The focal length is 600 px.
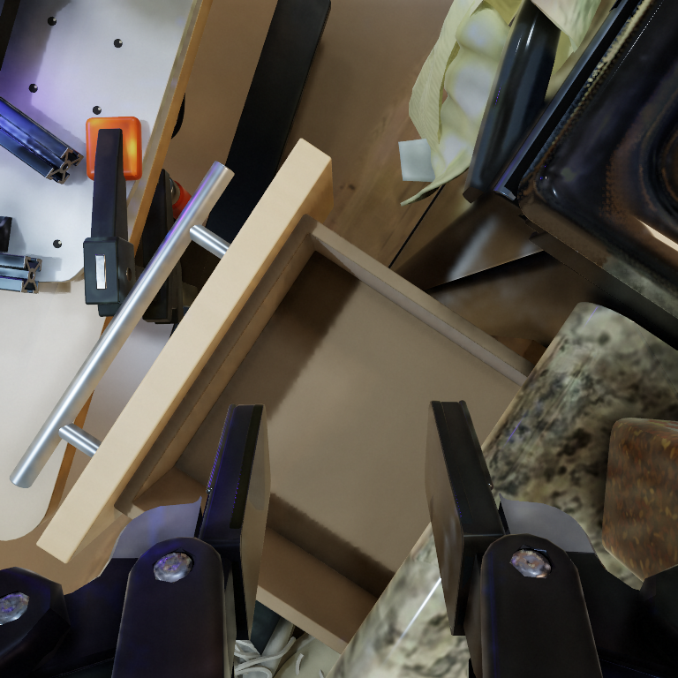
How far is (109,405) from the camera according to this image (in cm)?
110.0

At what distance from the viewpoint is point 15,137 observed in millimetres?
330

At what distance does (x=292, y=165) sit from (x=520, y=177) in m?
0.110

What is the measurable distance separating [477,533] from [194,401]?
24.4cm

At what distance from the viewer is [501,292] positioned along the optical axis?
0.371 meters

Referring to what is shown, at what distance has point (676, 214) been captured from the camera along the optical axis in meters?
0.186

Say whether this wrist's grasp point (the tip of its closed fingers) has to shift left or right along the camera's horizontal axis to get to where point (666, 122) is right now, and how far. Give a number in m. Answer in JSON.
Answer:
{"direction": "right", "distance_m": 0.098}

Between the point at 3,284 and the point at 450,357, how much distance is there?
26.5cm

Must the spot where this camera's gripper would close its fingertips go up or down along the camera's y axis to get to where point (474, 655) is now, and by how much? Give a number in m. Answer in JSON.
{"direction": "down", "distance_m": 0.024}

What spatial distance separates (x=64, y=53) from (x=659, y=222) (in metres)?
0.328

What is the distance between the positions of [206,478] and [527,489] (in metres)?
0.220

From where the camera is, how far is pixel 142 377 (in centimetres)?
109.9

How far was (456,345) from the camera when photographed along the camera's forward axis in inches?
15.31

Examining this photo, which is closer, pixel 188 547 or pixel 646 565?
pixel 188 547

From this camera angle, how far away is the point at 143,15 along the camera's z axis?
1.131ft

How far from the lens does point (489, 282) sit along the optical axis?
14.45 inches

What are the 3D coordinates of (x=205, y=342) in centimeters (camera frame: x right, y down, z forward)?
(-6.4, 0.1, 28.8)

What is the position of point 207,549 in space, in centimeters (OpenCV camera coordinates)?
(-1.7, 2.8, 7.9)

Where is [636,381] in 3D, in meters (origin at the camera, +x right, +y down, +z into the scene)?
(0.121, 0.017, 0.246)

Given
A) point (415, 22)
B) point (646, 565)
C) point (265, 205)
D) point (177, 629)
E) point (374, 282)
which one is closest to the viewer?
point (177, 629)

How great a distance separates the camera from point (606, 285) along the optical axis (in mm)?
236

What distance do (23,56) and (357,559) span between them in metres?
0.365

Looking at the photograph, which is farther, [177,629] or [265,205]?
[265,205]

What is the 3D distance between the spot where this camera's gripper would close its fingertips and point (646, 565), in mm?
146

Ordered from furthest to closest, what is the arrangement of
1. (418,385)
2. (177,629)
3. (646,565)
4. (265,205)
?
(418,385), (265,205), (646,565), (177,629)

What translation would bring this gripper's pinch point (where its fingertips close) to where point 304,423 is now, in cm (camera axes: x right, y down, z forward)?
(-2.4, 3.4, 26.8)

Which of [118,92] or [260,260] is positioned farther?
[118,92]
